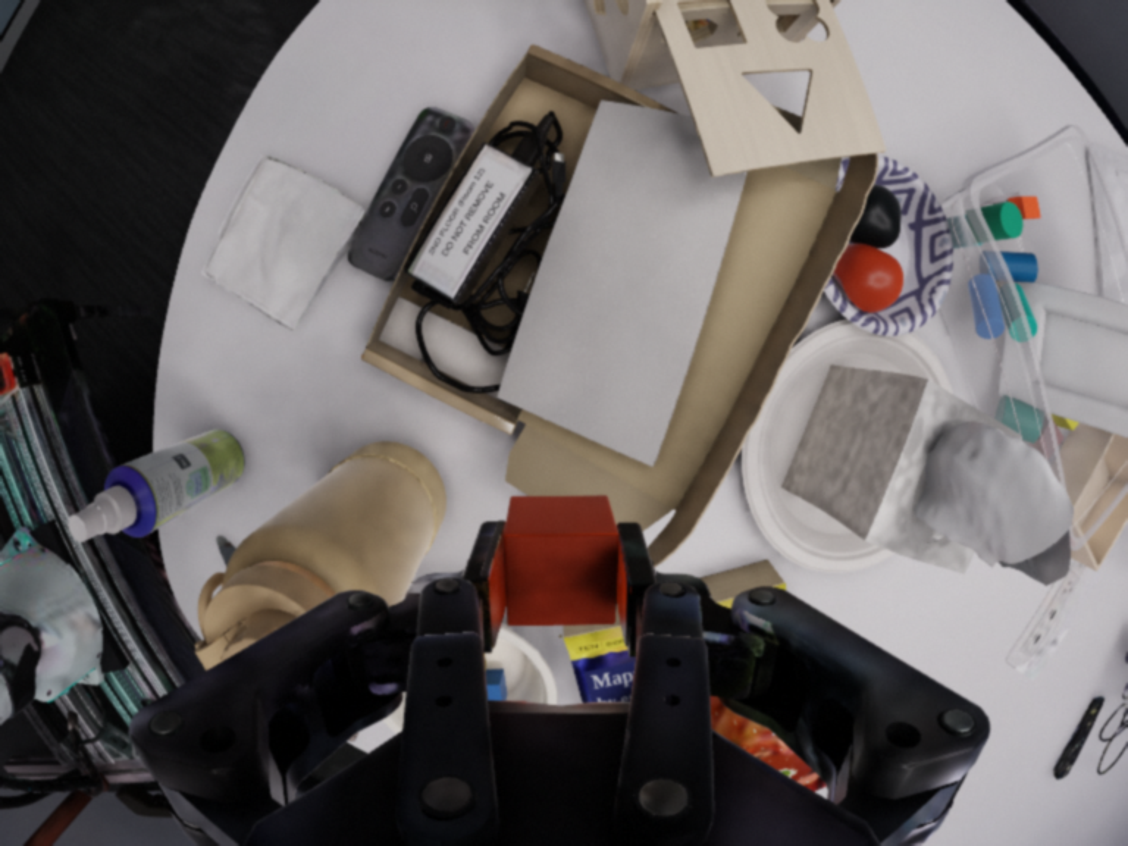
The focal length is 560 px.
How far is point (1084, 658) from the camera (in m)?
0.533
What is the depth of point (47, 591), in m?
0.350
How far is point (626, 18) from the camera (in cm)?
29.1
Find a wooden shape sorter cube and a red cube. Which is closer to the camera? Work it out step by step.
Wooden shape sorter cube: at (732, 115), depth ≈ 27.2 cm
Red cube: at (544, 548), depth ≈ 14.1 cm
Compare the depths: 14.1 < 27.2
Closer to the camera: red cube
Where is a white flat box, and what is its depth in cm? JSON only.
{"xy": [639, 323], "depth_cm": 35.2}
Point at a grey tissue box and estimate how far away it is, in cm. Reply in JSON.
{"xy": [906, 416], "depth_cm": 31.4}
